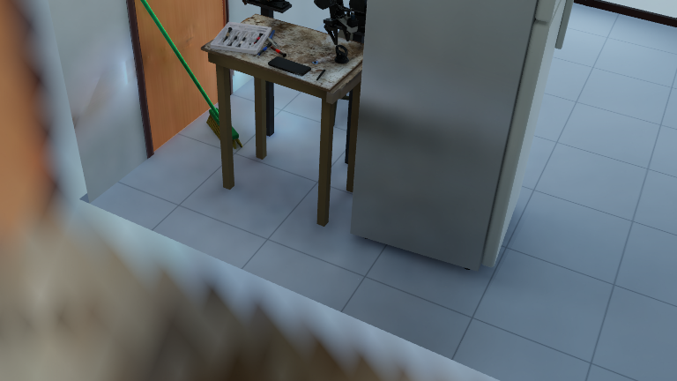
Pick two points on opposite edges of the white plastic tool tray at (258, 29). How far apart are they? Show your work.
True span: about 19.5 cm
Opposite edges: (217, 34), (265, 41)
Span in the image = sqrt((265 - 217)^2 + (41 - 34)^2) = 49 px
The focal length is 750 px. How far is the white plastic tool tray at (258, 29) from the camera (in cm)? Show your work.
Depth = focal length * true span / span in the image = 750 * 19.5 / 49 = 298.5 cm
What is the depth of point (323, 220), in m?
3.21
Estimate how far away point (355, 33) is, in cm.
315.0
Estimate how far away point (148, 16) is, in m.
3.23
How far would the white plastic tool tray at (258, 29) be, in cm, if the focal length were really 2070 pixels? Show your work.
Depth = focal length * true span / span in the image = 2070 * 19.5 / 49 = 823.8 cm
